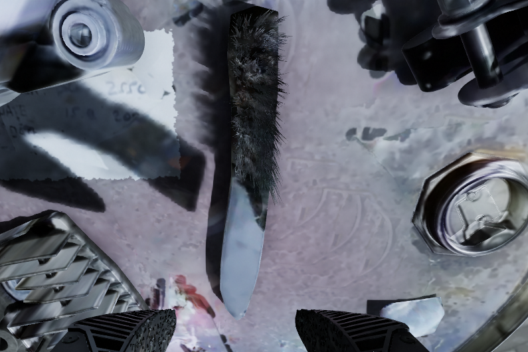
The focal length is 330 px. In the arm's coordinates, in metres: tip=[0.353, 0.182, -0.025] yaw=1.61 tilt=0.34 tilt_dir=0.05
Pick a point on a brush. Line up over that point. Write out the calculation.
Brush: at (239, 285)
Spot straight below the gripper: (233, 245)
Offset right in the picture ~ 0.005 m
Offset up in the picture ~ -0.034 m
Picture right, in the arm's axes = (cos(yaw), sin(yaw)) = (cos(1.61), sin(1.61)) = (-0.039, 0.999)
Picture up, in the arm's axes = (-sin(yaw), cos(yaw)) = (-0.999, -0.039)
Move = offset right * picture right + offset up * picture up = 0.005 * (-0.039, 0.999) + (-0.034) * (-0.999, -0.039) = (0.034, 0.006) m
Goal = tip + move = (0.353, 0.182) + (0.034, 0.006) = (0.387, 0.188) m
Distance to move = sqrt(0.034**2 + 0.006**2) = 0.035 m
Already lined up (within 0.02 m)? 0.035 >= 0.02, so no
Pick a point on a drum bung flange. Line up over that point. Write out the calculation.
Drum bung flange: at (427, 206)
Spot straight below the gripper: (233, 245)
Offset right in the picture ~ 0.131 m
Offset up in the picture ~ 0.021 m
Picture right, in the arm's axes = (cos(yaw), sin(yaw)) = (cos(1.61), sin(1.61)) = (-0.039, 0.999)
Picture up, in the arm's axes = (-sin(yaw), cos(yaw)) = (-0.999, -0.039)
Move = offset right * picture right + offset up * picture up = 0.131 * (-0.039, 0.999) + 0.021 * (-0.999, -0.039) = (-0.026, 0.130) m
Goal = tip + move = (0.353, 0.182) + (-0.026, 0.130) = (0.327, 0.312) m
Distance to move = sqrt((-0.026)**2 + 0.130**2) = 0.133 m
Already lined up (within 0.02 m)? 0.133 >= 0.02, so no
